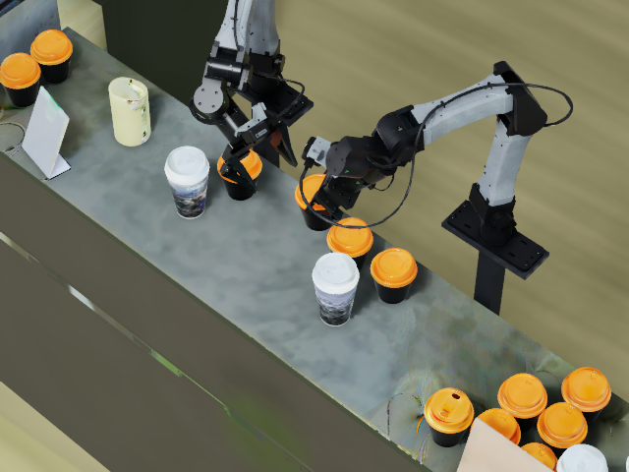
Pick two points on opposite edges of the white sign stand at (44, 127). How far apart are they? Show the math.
Actual size: about 18.2 cm
Edges: (43, 87), (46, 175)
Size in the image = sqrt((46 - 43)^2 + (175 - 87)^2) = 88 px
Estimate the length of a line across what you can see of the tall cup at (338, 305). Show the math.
Actual size: about 6.3 cm
Edges: (318, 305), (351, 306)
Size in the image = sqrt((351 - 318)^2 + (306 - 305)^2) = 33 px
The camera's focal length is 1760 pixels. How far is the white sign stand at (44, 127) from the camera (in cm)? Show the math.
Depth = focal length * actual size / size in the image = 1760 * 18.2 / 88 = 364.0 cm
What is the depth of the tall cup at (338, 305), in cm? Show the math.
Depth = focal length * actual size / size in the image = 1760 * 6.3 / 33 = 336.0 cm
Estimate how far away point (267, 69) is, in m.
3.65
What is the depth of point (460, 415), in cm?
315.3
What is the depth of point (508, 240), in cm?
350.1
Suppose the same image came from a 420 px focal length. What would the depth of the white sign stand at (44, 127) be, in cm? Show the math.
Depth = focal length * actual size / size in the image = 420 * 18.2 / 88 = 86.9 cm
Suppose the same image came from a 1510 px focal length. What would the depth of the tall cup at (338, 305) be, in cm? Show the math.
Depth = focal length * actual size / size in the image = 1510 * 6.3 / 33 = 288.3 cm
